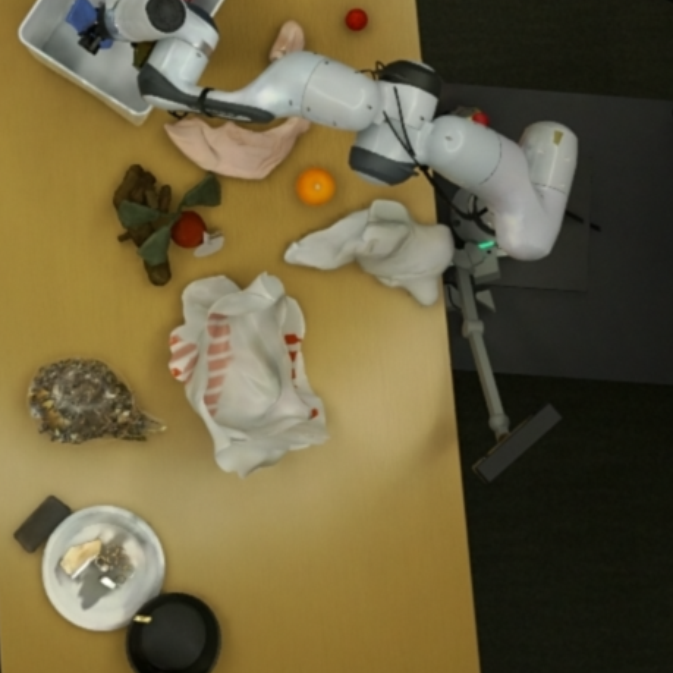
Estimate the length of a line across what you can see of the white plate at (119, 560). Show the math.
Physical size: about 22.6 cm
Opposite edges: (58, 609), (145, 523)
Size in pixels = sqrt((145 - 58)^2 + (609 - 523)^2) = 122 px
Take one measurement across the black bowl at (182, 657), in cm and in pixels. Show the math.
Physical size: about 17.7 cm
Opposite edges: (126, 642), (221, 642)
Size in pixels = 221 - 126 = 95 px
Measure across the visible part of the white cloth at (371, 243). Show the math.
Physical size: about 14.2 cm
Opposite edges: (363, 271), (386, 200)
Size in pixels = sqrt((386 - 363)^2 + (271 - 200)^2) = 75 px
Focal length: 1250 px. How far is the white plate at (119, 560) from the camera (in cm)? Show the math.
Depth = focal length * physical size / size in pixels = 1250 * 22.6 / 122 = 231.6 cm
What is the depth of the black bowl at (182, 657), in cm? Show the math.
Depth = focal length * physical size / size in pixels = 1250 * 17.7 / 95 = 232.9 cm
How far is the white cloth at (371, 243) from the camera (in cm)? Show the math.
Depth = focal length * physical size / size in pixels = 1250 * 14.2 / 75 = 236.7 cm
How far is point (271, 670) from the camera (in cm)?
238.8
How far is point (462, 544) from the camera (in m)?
2.43
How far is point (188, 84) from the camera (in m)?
2.17
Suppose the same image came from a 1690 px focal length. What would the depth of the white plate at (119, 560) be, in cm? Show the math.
Depth = focal length * physical size / size in pixels = 1690 * 22.6 / 122 = 313.1 cm
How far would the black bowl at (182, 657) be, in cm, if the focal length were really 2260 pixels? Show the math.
Depth = focal length * physical size / size in pixels = 2260 * 17.7 / 95 = 421.1 cm
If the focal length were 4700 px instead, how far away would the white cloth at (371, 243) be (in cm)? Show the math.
Depth = focal length * physical size / size in pixels = 4700 * 14.2 / 75 = 889.9 cm
